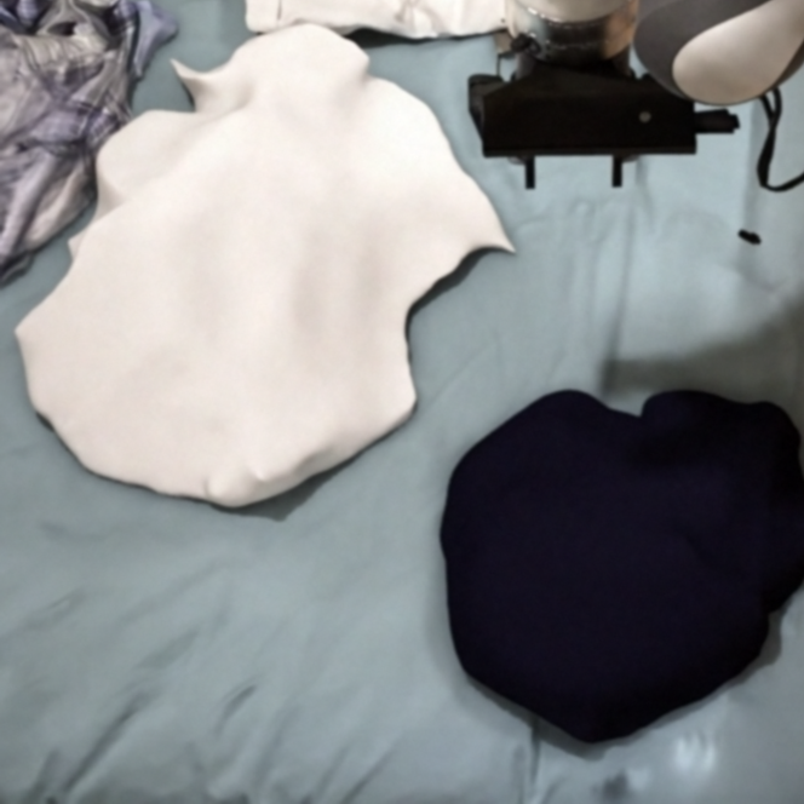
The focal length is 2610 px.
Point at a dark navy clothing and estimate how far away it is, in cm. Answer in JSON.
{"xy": [562, 601], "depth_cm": 179.8}
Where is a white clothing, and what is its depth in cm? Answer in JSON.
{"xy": [214, 336], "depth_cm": 194.2}
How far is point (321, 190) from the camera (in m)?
2.03
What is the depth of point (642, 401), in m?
1.97
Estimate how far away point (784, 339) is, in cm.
200.9
